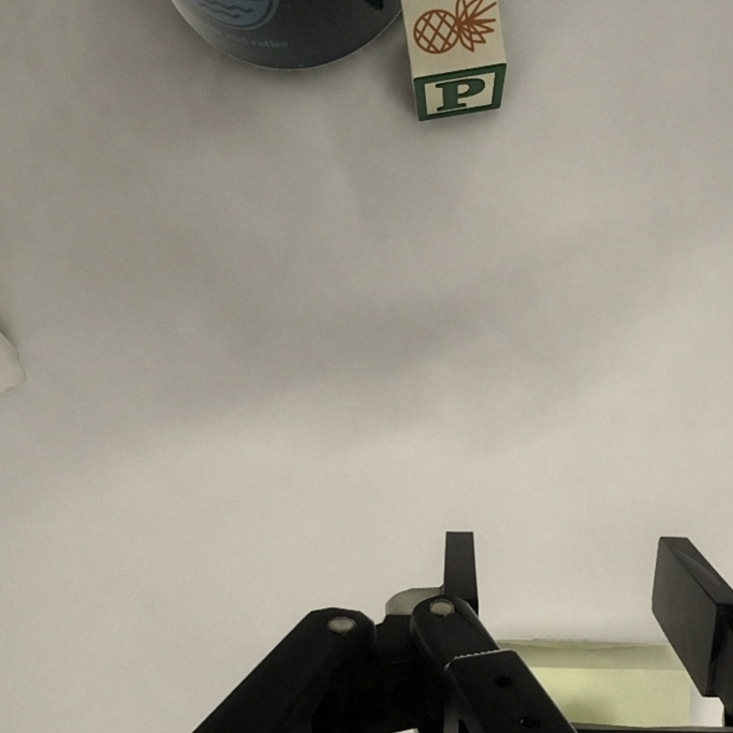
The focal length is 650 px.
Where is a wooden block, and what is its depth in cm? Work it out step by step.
Pixel: (451, 45)
Opposite edges: (407, 51), (503, 37)
Apparent size = sqrt((503 - 407)**2 + (51 - 37)**2) = 97 px
Actual size ~ 3.0 cm
Distance = focal length * actual size / apparent size = 650 * 3.0 / 97 = 20.1 cm
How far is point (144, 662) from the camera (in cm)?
24.9
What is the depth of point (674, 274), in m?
0.23
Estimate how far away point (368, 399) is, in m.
0.24
